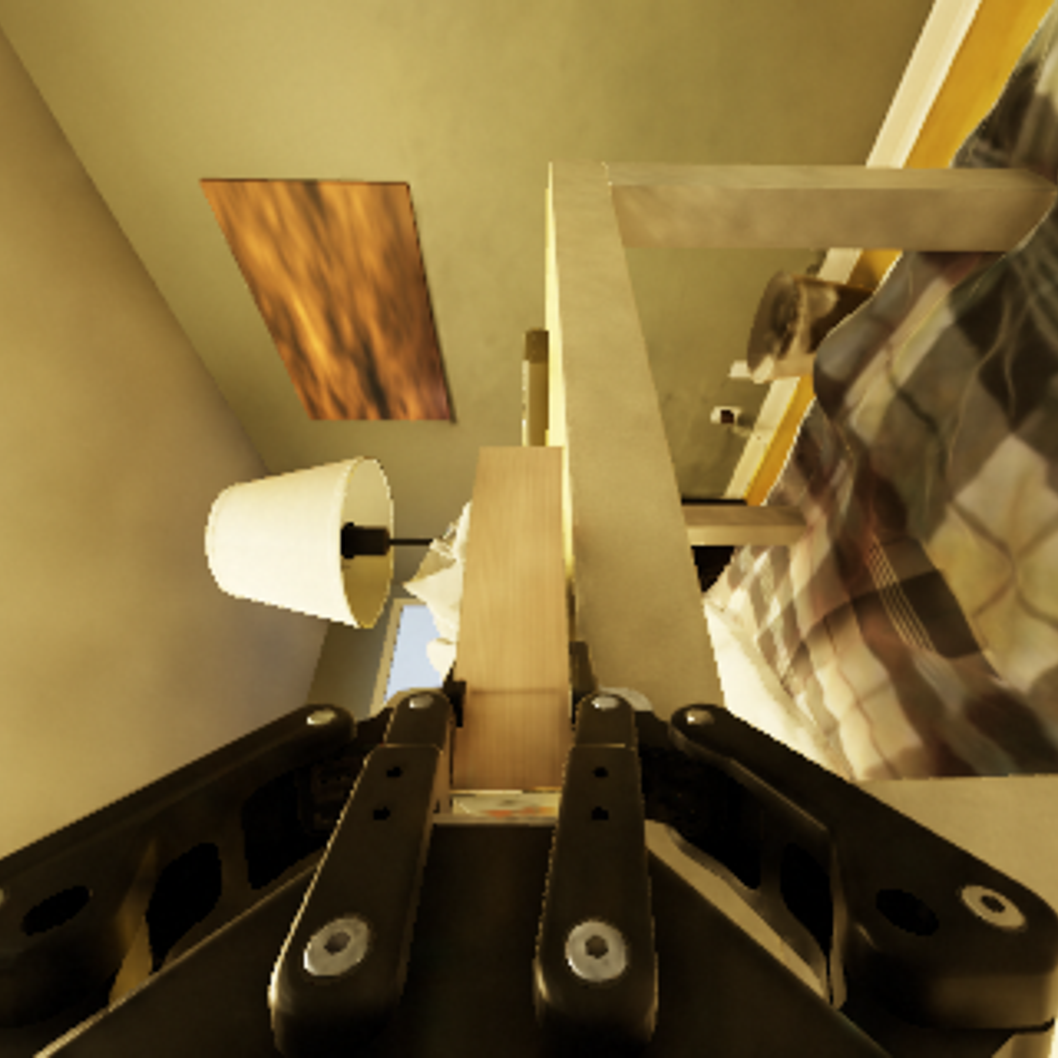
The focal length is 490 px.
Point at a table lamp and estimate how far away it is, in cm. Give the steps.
Position in the image: (328, 527)
Edge pixels: (300, 611), (337, 463)
Apparent size = √((337 − 300)² + (611 − 463)²) = 153 px
Actual size ≈ 18.7 cm
Distance = focal length × actual size / apparent size = 490 × 18.7 / 153 = 59.9 cm
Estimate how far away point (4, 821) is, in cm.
124.6
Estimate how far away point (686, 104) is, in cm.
137.1
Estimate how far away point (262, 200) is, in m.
1.509
